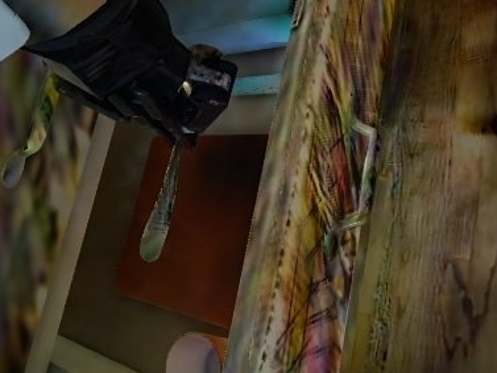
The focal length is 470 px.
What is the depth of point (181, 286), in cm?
42.8
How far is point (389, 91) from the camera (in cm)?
102.1
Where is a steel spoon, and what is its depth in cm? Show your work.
Position in the image: (157, 226)
Endpoints: (146, 260), (179, 161)
Apparent size = √((179 - 146)² + (260 - 161)²) = 104 px
Actual size ≈ 8.0 cm
Depth = focal length × actual size / apparent size = 470 × 8.0 / 104 = 36.2 cm
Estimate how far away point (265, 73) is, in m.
0.47
